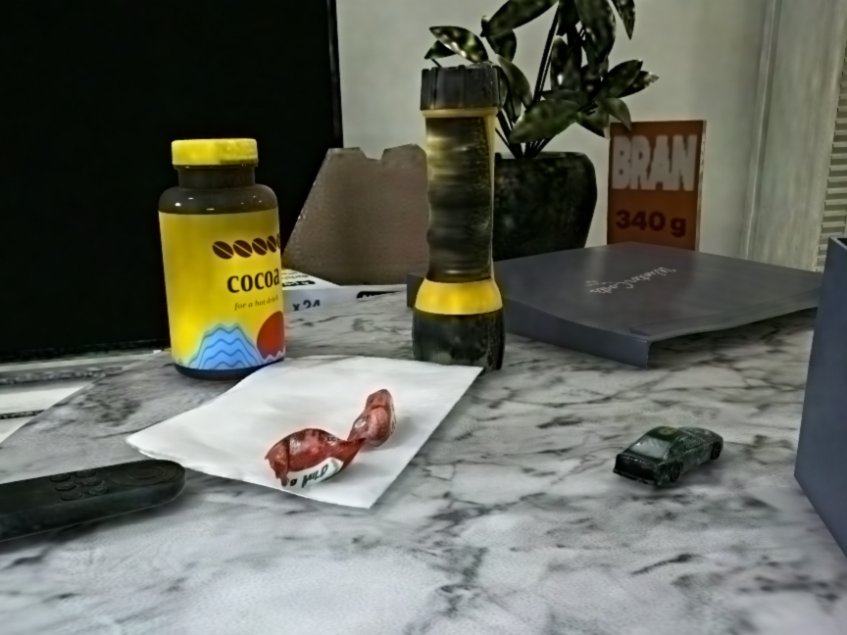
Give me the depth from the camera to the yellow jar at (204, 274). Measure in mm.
Approx. 583 mm.
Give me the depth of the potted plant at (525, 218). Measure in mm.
Approx. 1051 mm.
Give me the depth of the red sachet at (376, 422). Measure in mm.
Approx. 468 mm.
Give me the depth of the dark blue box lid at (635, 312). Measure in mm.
Approx. 693 mm.
